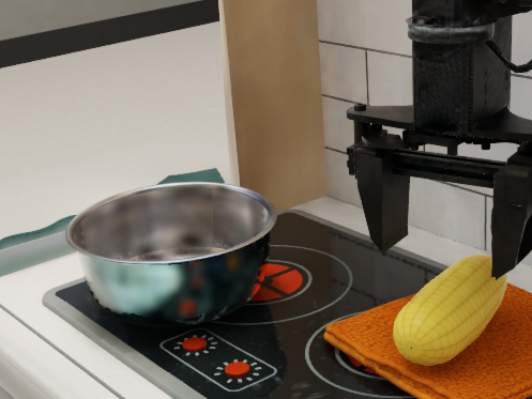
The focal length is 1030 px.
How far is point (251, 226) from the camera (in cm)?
59.8
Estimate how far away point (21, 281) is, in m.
0.631
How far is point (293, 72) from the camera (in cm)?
68.1
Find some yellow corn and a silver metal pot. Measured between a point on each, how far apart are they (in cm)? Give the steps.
Yellow corn: pixel (430, 318), depth ~ 45.5 cm
Silver metal pot: pixel (182, 249), depth ~ 62.3 cm
Difference in the image plane ~ 11.7 cm
Depth difference = 62.3 - 45.5 = 16.8 cm
Distance = sqrt(difference in the image plane**2 + depth difference**2) = sqrt(11.7**2 + 16.8**2) = 20.5 cm
